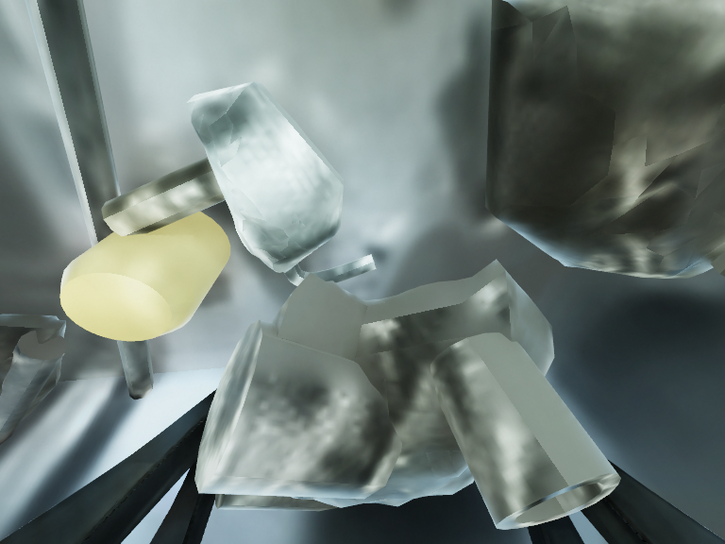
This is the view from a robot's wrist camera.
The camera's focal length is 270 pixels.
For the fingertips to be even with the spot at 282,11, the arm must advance 0.6 inches.
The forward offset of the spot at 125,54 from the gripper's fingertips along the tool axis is 0.4 inches.
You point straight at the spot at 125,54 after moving 2.1 inches to the left and 3.8 inches up.
